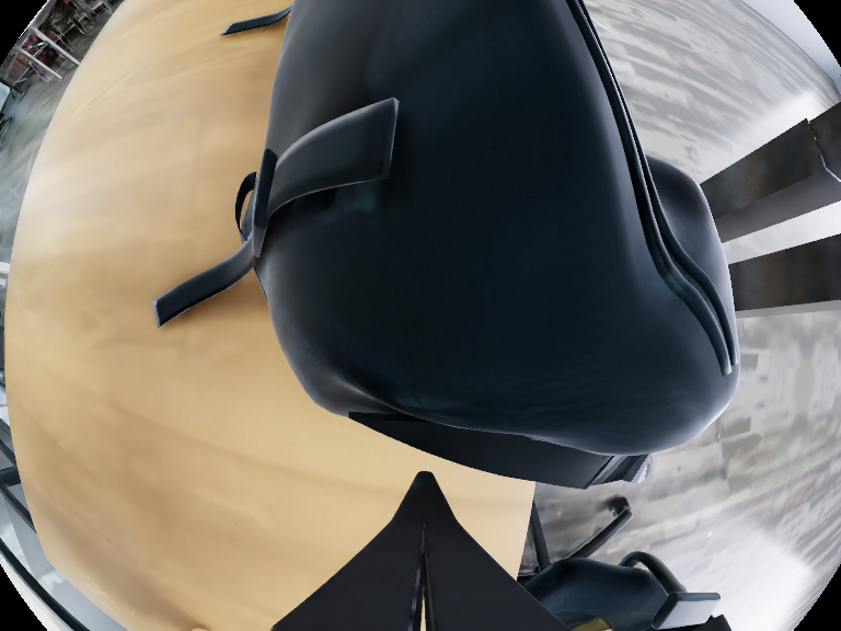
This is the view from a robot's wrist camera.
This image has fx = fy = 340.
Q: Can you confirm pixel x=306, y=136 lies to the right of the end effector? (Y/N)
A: N
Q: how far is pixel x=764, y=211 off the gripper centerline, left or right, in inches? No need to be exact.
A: 13 inches right
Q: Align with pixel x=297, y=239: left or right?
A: left
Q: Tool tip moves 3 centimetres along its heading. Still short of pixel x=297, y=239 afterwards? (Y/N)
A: N
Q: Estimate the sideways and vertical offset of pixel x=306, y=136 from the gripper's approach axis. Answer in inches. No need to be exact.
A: 1 inch left, 4 inches up
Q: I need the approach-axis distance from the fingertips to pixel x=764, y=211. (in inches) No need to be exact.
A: about 5 inches
